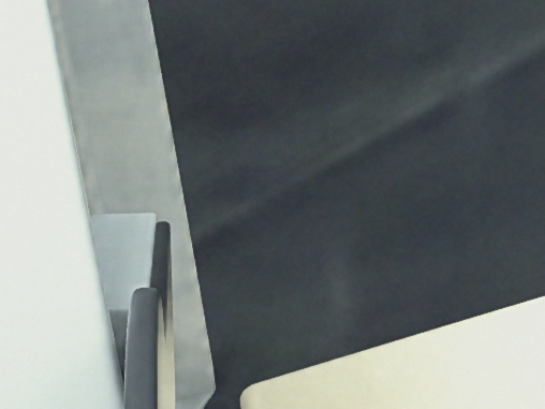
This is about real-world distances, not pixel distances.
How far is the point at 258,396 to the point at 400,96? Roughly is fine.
Roughly 29 cm in a straight line.
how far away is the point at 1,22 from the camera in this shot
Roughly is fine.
Maybe 10 cm.
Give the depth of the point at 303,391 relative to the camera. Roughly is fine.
I'd say 50 cm.
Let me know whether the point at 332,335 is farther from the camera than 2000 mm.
no
